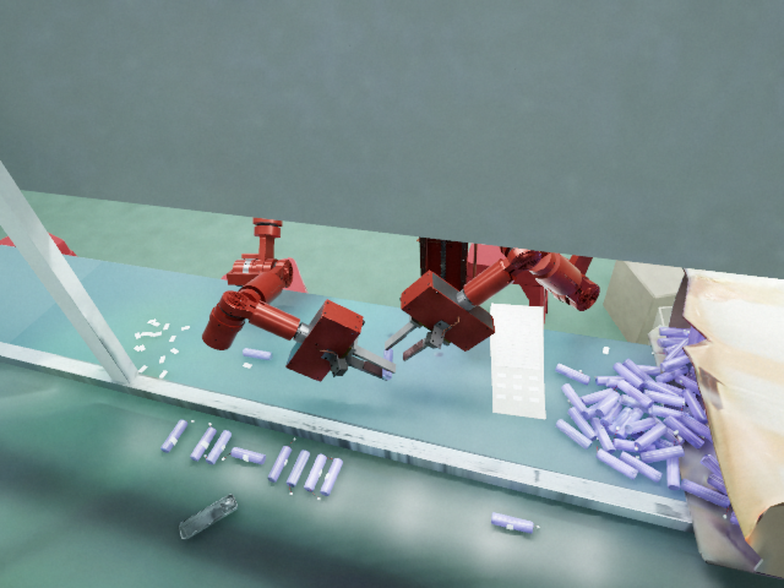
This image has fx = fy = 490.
- Looking at the picture, what's the actual width of the white sticker sheet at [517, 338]? Reply in plain English.
- For the white sticker sheet, the width is 110 millimeters.
- Need depth of the white sticker sheet from the camera. Reply in plain English.
- The white sticker sheet appears at a camera distance of 1089 millimeters.
